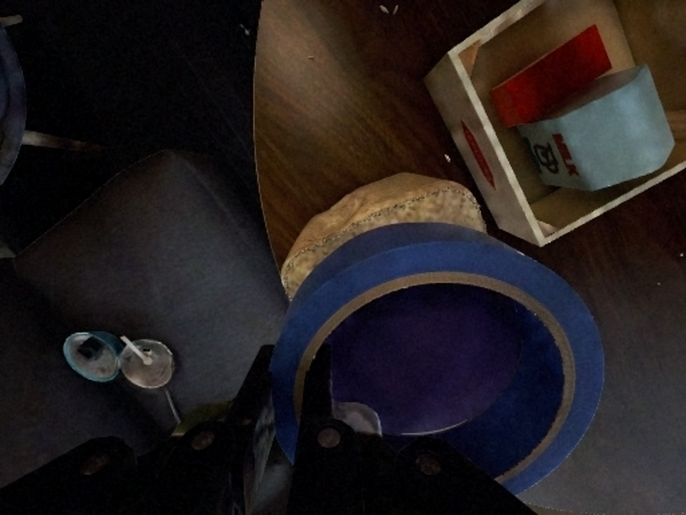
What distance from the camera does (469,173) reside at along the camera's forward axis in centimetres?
25.5

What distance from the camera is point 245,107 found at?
1.190 m

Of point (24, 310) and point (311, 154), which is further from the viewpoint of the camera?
point (24, 310)

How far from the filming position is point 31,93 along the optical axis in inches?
46.89

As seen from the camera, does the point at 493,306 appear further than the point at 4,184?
No

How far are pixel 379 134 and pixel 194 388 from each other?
1.111 m

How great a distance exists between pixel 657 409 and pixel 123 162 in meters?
1.572

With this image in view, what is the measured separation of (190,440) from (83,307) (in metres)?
1.214

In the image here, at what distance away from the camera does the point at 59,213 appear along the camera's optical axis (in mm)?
1320

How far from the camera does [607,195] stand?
0.206 m

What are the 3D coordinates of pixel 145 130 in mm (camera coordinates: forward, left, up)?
(1220, 741, 475)

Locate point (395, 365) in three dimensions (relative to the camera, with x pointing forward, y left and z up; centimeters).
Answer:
(12.9, -2.1, -4.3)

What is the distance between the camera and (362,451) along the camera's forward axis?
0.069m

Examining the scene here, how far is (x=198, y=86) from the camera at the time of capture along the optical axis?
1.173m

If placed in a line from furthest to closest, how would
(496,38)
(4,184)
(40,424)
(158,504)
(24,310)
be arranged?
(4,184)
(24,310)
(40,424)
(496,38)
(158,504)

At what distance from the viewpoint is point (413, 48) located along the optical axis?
0.757 ft

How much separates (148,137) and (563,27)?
1.371m
